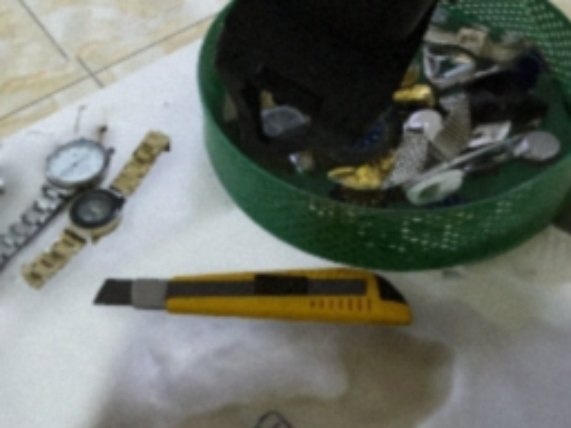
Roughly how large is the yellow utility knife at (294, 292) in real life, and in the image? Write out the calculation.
True span ≈ 16.1 cm
Edges: (103, 283), (405, 298)
Apparent span = √((405 − 103)² + (298 − 283)²) = 302 px
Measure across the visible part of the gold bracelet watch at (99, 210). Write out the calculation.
True span ≈ 12.0 cm
Edges: (28, 282), (169, 141)
Apparent span = √((169 − 28)² + (282 − 141)²) = 199 px
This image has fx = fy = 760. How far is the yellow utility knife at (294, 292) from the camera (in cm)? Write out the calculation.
Distance from the camera = focal length × true span / apparent span = 760 × 16.1 / 302 = 40.5 cm
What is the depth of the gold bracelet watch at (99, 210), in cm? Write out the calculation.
Distance from the camera = focal length × true span / apparent span = 760 × 12.0 / 199 = 45.8 cm
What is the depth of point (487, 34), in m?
0.520
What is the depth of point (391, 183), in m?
0.434
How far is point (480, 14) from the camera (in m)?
0.533
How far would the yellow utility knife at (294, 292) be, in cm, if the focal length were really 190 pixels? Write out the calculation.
Distance from the camera = focal length × true span / apparent span = 190 × 16.1 / 302 = 10.1 cm
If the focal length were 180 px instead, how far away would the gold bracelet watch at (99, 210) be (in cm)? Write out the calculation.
Distance from the camera = focal length × true span / apparent span = 180 × 12.0 / 199 = 10.9 cm
